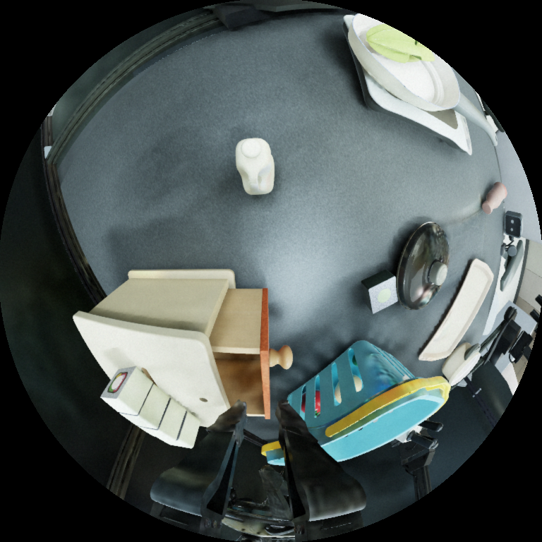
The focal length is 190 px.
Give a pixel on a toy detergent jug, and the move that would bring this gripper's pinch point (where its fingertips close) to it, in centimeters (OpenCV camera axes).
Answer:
(250,166), offset (-0.7, -14.7, 0.4)

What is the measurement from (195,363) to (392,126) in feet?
0.934

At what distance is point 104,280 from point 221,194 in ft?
0.729

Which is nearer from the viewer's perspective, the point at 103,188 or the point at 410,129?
the point at 410,129

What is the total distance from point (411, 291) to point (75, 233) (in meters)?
0.466

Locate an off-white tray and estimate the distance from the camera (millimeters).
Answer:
(437, 347), 259 millimeters

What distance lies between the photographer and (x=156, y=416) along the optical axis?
0.326ft

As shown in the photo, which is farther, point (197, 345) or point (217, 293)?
point (217, 293)

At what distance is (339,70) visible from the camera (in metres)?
0.107

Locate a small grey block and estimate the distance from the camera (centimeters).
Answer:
[382,288], 18.0 centimeters

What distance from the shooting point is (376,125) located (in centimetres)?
13.3

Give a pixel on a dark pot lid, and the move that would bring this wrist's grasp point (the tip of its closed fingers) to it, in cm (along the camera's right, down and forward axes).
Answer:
(425, 258), offset (17.7, -9.7, 6.0)

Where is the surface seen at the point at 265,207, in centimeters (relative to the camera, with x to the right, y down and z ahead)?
(-0.6, -6.0, 17.1)

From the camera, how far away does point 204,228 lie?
17.8cm

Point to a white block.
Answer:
[185, 428]

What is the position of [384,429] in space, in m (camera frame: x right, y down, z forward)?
(0.185, 0.258, 0.187)

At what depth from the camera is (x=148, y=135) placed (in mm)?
135

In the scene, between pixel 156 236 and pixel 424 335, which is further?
pixel 424 335

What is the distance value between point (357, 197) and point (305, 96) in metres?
0.118

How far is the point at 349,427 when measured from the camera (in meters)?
0.121

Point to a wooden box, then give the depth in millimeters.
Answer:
(204, 321), 125 millimeters

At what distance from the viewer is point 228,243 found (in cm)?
18.4

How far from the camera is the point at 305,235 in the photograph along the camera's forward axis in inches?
7.13
